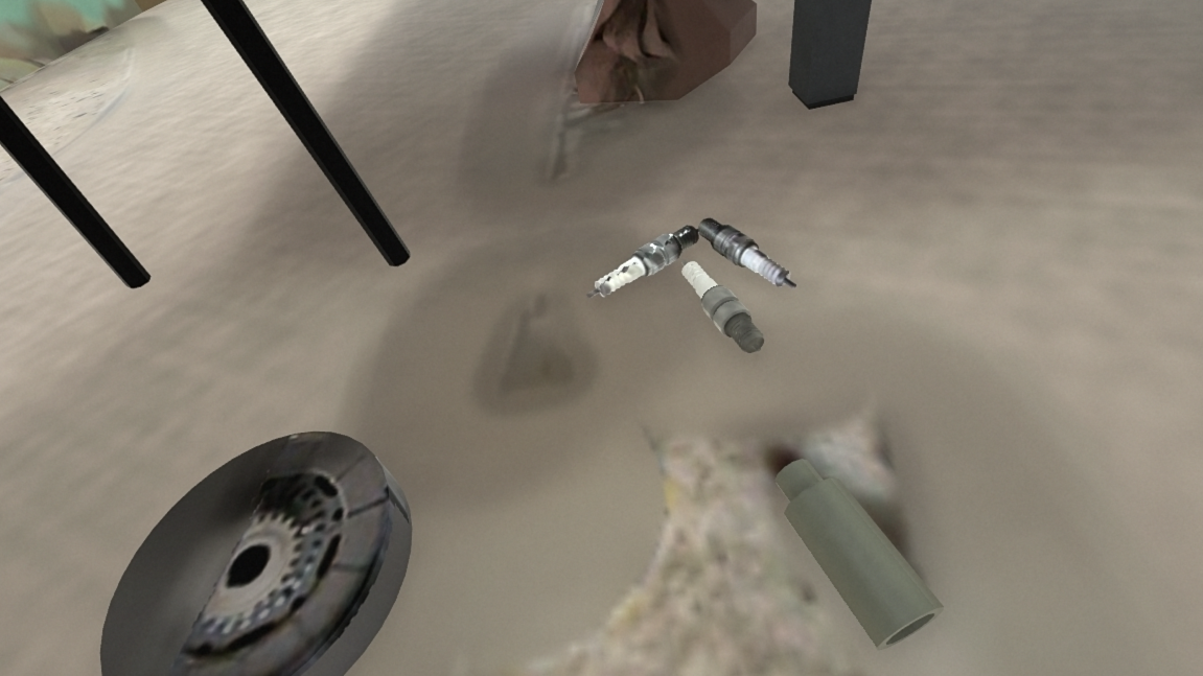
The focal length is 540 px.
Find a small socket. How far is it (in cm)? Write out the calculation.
Location: (828, 508)
Edges: (821, 569), (880, 529)
Apparent size = √((880 − 821)² + (569 − 529)²) = 71 px
Physical size ≈ 2.5 cm
Depth = focal length × physical size / apparent size = 540 × 2.5 / 71 = 19.0 cm
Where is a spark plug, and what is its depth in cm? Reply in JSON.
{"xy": [740, 253], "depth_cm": 32.1}
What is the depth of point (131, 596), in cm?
22.1
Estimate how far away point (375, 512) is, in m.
0.228
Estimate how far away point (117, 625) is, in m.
0.213
